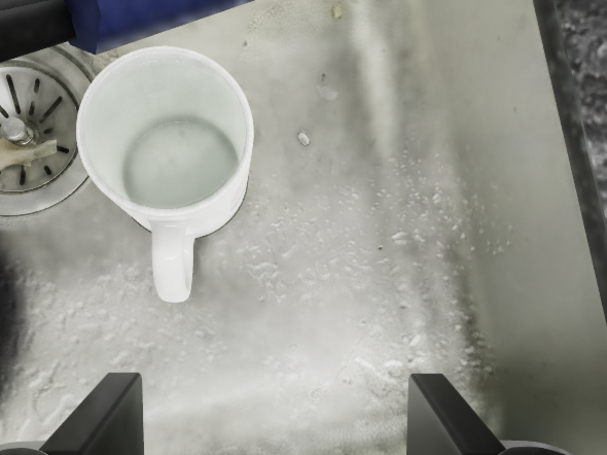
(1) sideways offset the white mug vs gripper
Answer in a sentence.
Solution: Laterally, the white mug lies away from the gripper tips by 5.2 centimetres to the left.
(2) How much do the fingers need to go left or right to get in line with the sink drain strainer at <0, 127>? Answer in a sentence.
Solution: Compared with the fingertips, the sink drain strainer at <0, 127> sits off to the side by 18.3 centimetres to the left.
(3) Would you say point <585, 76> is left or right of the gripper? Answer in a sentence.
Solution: Measured against the claw, point <585, 76> lies right.
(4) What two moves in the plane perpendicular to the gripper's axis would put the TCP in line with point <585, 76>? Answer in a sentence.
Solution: The alignment correction needed for point <585, 76> in the end effector's frame is 12.7 centimetres to the right and 9.5 centimetres up.
